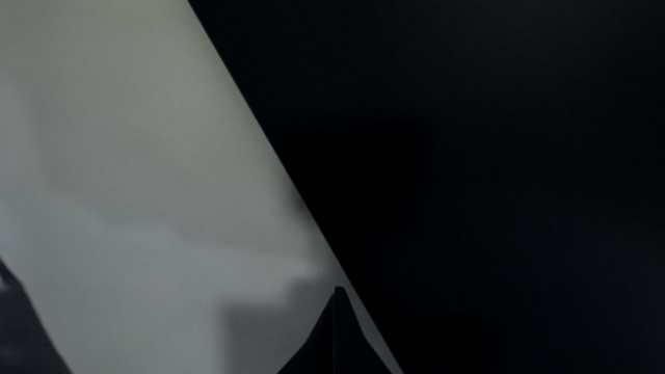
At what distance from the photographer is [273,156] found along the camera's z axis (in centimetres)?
12.1

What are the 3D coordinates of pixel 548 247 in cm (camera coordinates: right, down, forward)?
(6.0, 1.7, 8.4)

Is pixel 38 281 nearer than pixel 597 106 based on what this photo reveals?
No

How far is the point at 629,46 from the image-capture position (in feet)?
0.210

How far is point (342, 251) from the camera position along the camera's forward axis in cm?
10.8

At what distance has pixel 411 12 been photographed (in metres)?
0.075

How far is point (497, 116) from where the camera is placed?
0.077m

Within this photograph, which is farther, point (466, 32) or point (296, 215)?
point (296, 215)

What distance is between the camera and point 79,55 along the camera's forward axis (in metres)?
0.114

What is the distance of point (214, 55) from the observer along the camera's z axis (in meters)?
0.113

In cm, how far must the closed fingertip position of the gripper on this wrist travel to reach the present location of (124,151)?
10.3

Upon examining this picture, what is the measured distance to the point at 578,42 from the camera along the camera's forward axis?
0.066 metres

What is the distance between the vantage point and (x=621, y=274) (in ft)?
0.264

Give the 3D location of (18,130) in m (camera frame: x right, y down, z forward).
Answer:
(-0.124, -0.022, 0.120)

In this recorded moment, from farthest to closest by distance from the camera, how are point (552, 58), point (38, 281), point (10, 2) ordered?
point (38, 281) → point (10, 2) → point (552, 58)

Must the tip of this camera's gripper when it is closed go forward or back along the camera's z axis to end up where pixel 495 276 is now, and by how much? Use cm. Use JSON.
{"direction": "back", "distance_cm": 2.0}

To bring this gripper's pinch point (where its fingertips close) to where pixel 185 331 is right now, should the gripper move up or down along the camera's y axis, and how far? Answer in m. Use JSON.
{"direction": "down", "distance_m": 0.023}

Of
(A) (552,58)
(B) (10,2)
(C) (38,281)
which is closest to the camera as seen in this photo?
(A) (552,58)

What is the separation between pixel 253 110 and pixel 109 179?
72 mm

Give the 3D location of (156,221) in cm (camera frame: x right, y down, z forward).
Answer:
(-7.4, 1.5, 12.7)

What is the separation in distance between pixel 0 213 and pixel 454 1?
7.25 inches

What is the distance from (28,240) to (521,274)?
0.189m

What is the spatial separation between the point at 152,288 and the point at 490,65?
0.151 metres

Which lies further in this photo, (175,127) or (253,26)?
(175,127)

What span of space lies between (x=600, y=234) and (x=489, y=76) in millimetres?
50

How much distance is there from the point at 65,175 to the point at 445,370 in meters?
0.166

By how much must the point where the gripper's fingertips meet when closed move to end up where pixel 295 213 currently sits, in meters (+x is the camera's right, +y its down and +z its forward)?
(-0.017, -0.032, 0.014)
